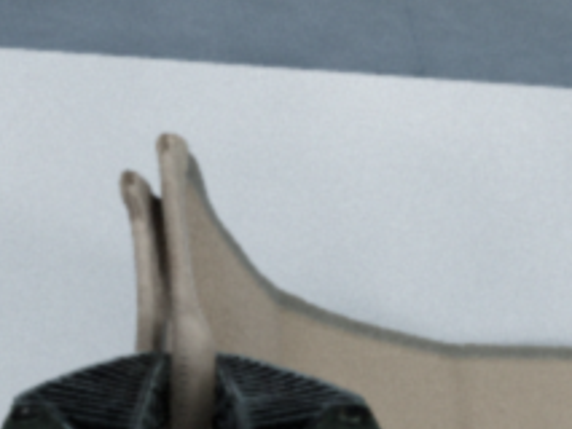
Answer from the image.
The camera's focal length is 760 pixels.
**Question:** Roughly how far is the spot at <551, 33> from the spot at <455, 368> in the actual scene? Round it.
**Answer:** About 1.63 m apart.

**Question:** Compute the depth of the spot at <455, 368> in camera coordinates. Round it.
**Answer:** That's 0.56 m.

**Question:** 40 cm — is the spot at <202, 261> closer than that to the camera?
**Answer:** Yes.

